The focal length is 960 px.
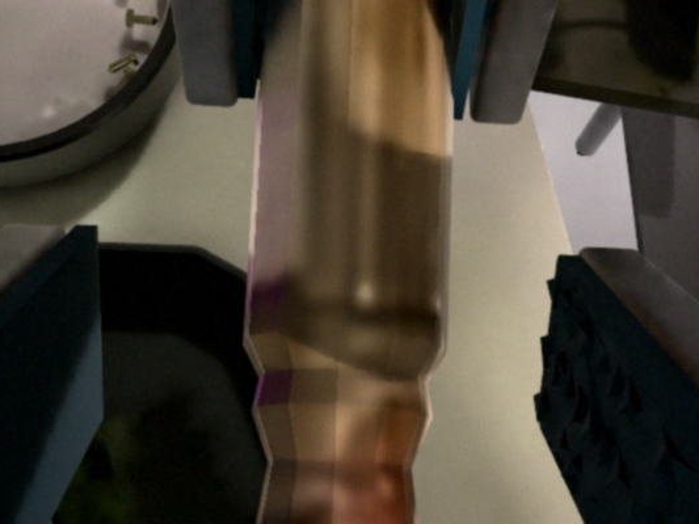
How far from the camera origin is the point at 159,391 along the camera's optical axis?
0.183 m

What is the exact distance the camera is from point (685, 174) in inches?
25.62

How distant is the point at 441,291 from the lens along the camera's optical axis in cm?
10.1

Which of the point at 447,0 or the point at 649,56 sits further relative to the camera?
the point at 649,56

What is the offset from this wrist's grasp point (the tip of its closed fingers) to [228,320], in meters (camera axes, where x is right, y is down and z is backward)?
(-0.021, 0.004, -0.093)

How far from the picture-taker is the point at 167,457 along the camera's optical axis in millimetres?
179

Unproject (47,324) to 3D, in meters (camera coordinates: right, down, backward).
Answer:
(-0.024, 0.005, -0.075)

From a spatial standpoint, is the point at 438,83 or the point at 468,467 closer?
the point at 438,83

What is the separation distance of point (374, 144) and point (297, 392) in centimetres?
2.6

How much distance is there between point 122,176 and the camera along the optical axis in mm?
213

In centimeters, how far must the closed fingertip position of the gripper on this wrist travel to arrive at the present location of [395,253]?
1.1

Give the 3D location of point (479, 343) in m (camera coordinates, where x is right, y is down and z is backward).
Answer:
(0.028, 0.018, -0.205)

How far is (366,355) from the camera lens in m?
0.094

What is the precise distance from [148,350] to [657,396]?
0.444 ft

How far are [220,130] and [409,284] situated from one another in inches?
5.12

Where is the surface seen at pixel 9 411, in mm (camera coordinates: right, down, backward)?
(-24, 10, -67)

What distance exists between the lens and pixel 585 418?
0.078m

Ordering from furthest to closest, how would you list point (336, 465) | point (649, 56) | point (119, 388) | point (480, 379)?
point (649, 56) → point (480, 379) → point (119, 388) → point (336, 465)

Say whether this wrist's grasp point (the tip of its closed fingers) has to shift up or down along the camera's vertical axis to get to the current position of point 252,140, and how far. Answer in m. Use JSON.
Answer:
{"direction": "up", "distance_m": 0.034}

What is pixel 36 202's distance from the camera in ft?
0.692

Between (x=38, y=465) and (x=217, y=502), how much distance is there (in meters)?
0.107

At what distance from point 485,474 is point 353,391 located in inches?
4.44

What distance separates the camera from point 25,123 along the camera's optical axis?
209mm

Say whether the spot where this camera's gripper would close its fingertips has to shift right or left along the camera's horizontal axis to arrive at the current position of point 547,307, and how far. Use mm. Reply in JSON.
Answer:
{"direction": "right", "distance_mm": 46}

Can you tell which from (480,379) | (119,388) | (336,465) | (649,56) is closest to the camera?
(336,465)

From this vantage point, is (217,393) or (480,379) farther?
(480,379)

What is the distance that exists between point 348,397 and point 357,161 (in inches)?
0.93
